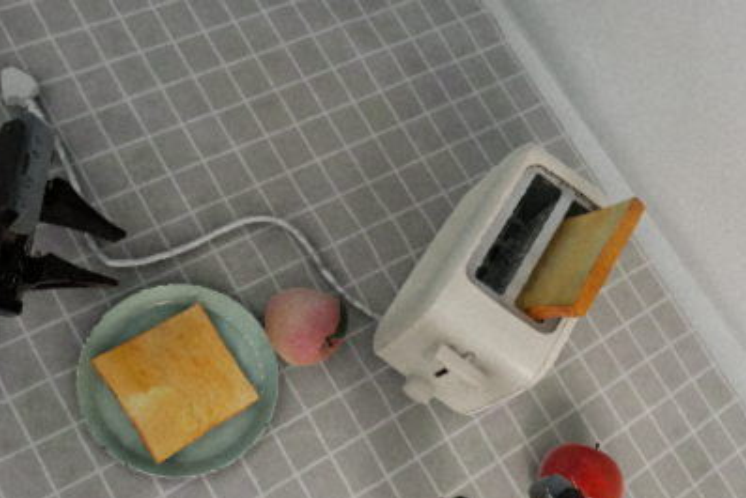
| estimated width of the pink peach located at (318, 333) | 8.0 centimeters. |
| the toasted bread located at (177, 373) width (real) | 10.8 centimeters. |
